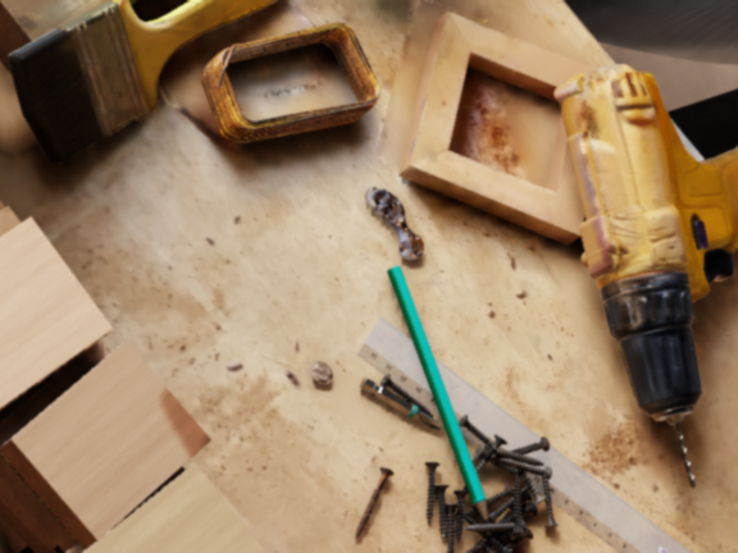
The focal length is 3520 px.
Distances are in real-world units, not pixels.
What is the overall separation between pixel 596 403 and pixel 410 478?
0.124m

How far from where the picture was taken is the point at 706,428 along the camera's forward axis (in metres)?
1.919

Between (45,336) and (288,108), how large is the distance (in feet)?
0.855

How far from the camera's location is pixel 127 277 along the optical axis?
1.800 meters

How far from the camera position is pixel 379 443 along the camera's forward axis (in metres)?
1.831

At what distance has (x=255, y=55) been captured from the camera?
186.9 cm

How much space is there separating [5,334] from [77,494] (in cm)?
8.3

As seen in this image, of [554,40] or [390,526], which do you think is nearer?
[390,526]

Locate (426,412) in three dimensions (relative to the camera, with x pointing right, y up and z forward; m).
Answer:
(0.030, -0.072, 1.845)

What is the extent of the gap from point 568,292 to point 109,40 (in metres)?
0.296

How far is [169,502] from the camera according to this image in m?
1.667

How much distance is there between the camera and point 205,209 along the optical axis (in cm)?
183.2

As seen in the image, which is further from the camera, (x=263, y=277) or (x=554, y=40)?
(x=554, y=40)

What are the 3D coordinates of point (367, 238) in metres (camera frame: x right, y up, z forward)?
(-0.001, 0.020, 1.867)

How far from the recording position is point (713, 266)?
1.918 m

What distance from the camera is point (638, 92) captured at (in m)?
1.894
